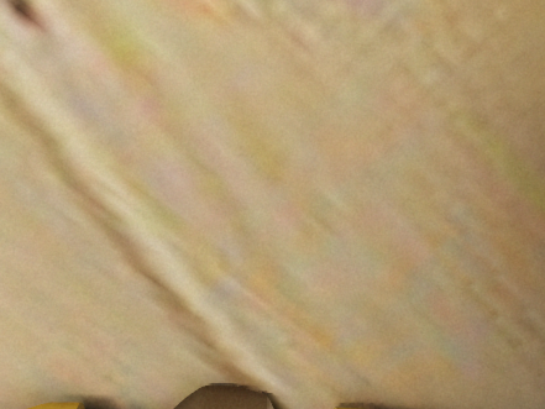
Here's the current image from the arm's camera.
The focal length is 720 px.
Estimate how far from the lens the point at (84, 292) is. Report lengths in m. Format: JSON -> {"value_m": 0.084}
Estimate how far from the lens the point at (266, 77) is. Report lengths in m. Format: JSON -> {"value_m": 0.071}
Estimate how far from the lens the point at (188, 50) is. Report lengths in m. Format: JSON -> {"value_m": 0.070}
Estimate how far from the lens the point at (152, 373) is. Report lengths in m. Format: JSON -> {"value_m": 0.091}
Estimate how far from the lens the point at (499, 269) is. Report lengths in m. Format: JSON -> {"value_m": 0.084}
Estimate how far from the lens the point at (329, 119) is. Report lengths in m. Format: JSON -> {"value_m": 0.074}
